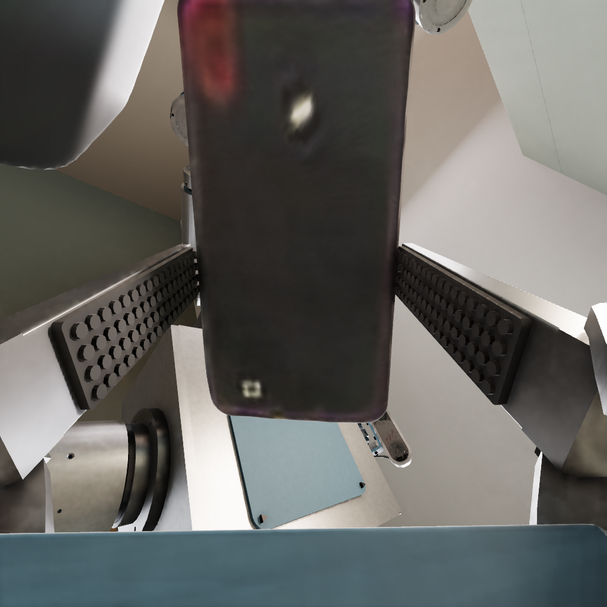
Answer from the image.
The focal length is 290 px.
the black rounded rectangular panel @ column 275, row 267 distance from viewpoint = 118 millimeters
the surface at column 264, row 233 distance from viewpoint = 115 millimeters
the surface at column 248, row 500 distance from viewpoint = 265 millimeters
